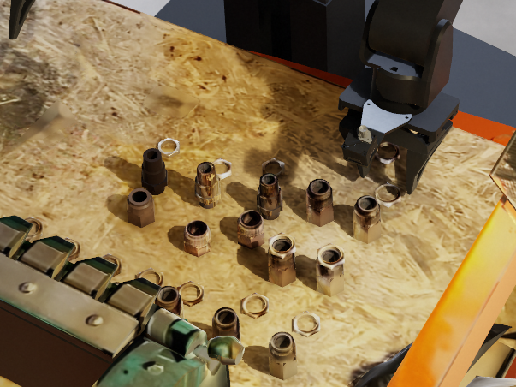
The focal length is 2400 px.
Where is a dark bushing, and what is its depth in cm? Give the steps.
Position in the image: (269, 190)
Endpoints: (256, 196), (282, 196)
Span in pixels = 282 - 256 = 26 px
Actual span ≈ 2.5 cm
Distance from the camera = focal length * actual span / span in pixels = 2400 * 2.5 / 26 = 230.8 cm
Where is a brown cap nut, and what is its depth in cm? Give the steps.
Position in the image: (136, 203)
Endpoints: (140, 188), (140, 227)
Span in pixels = 227 - 188 = 39 px
Actual span ≈ 3.9 cm
Distance from the camera = focal length * actual span / span in pixels = 2400 * 3.9 / 39 = 240.0 cm
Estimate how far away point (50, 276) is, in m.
2.048
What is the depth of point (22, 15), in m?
2.264
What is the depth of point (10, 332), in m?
2.054
